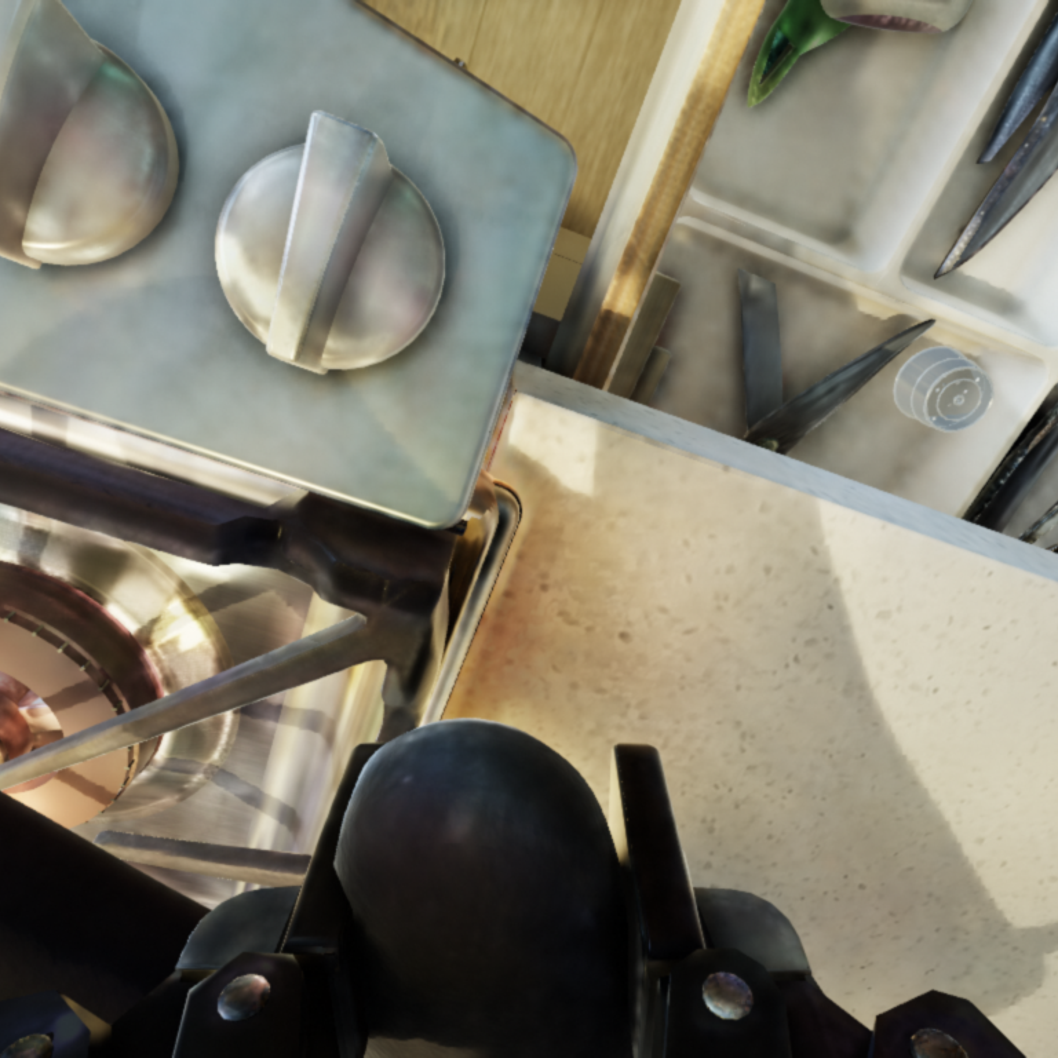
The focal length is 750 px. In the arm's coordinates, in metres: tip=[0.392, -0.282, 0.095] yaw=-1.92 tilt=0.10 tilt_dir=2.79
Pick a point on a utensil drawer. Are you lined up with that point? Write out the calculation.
Utensil drawer: pixel (635, 200)
Going straight down, the gripper lands at: (519, 478)
Gap right in the picture ≈ 0.042 m
Gap up in the picture ≈ 0.075 m
Picture right, in the arm's axes = (cos(yaw), sin(yaw)) = (cos(-1.92), sin(-1.92)) = (-0.342, -0.940)
Picture up, in the arm's axes = (-sin(yaw), cos(yaw)) = (0.940, -0.342)
Move = gap right × picture right + gap up × picture up = 0.042 × (-0.342, -0.940) + 0.075 × (0.940, -0.342) = (0.056, -0.065) m
New position = tip + move = (0.392, -0.282) + (0.056, -0.065) = (0.448, -0.347) m
Distance to move = √(0.056² + (-0.065)²) = 0.086 m
Lined up (within 0.02 m)? 0.086 ≥ 0.02, so no
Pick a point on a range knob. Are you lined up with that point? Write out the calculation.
Range knob: pixel (332, 255)
Going straight down, the gripper lands at: (519, 478)
Gap right in the picture ≈ -0.039 m
Gap up in the picture ≈ 0.071 m
Picture right, in the arm's axes = (cos(yaw), sin(yaw)) = (cos(-1.92), sin(-1.92)) = (-0.342, -0.940)
Picture up, in the arm's axes = (-sin(yaw), cos(yaw)) = (0.940, -0.342)
Move = gap right × picture right + gap up × picture up = -0.039 × (-0.342, -0.940) + 0.071 × (0.940, -0.342) = (0.080, 0.012) m
New position = tip + move = (0.392, -0.282) + (0.080, 0.012) = (0.472, -0.270) m
Distance to move = √(0.080² + 0.012²) = 0.081 m
Lined up (within 0.02 m)? 0.081 ≥ 0.02, so no
